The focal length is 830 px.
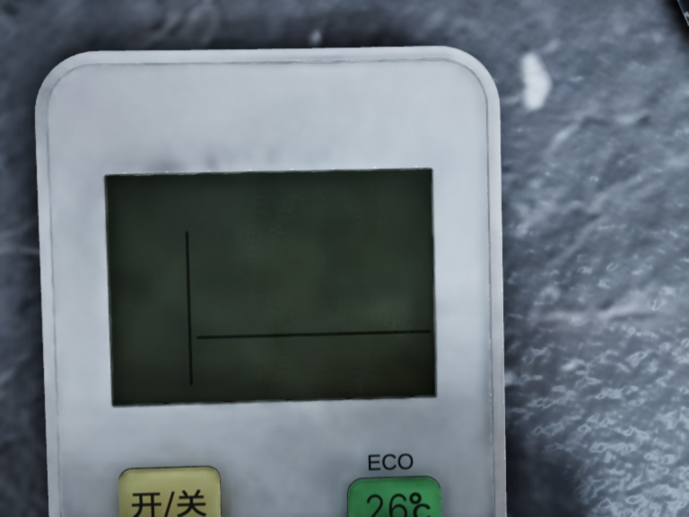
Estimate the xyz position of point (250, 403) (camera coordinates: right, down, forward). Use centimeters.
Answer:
(-1.1, 1.7, 9.6)

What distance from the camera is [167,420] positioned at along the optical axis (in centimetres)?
9.6

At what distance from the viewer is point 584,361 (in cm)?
11.5

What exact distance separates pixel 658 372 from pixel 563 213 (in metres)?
0.026

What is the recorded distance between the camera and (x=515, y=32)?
0.371 feet

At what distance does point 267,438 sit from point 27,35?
62 mm

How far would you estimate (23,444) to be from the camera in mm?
112

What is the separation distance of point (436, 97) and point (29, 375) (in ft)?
0.215

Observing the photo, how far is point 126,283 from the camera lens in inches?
3.79

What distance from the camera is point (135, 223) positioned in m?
0.096

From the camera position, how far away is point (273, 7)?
0.112 metres

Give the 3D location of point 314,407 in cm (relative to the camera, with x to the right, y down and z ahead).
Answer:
(-0.3, 1.7, 9.7)

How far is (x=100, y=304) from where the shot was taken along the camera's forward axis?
0.095 meters

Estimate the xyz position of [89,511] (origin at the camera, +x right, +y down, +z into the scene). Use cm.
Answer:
(-3.0, 2.9, 9.6)

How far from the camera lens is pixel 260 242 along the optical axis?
9.7 cm

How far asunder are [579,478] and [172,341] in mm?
60

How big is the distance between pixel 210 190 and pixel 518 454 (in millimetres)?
56

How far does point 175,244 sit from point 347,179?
2.1cm
